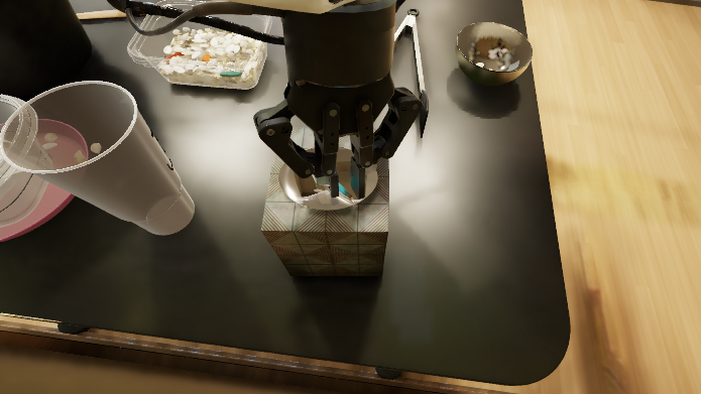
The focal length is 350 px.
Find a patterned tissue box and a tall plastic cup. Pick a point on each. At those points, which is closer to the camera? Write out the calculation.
Patterned tissue box: at (349, 250), depth ≈ 33.4 cm
Tall plastic cup: at (113, 166), depth ≈ 28.5 cm
Compare the depths: 28.5 < 33.4
Closer: tall plastic cup
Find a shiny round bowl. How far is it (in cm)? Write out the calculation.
Pixel: (514, 54)
Opposite edges: (455, 53), (532, 53)
Size in pixels = 532 - 455 = 77 px
True size ≈ 12.6 cm
Distance = focal length * true size / size in pixels = 350 * 12.6 / 77 = 57.3 cm
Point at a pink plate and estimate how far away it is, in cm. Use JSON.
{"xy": [63, 198], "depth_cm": 43.2}
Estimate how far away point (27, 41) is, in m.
0.463
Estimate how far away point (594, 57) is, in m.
1.757
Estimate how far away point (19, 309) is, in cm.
36.6
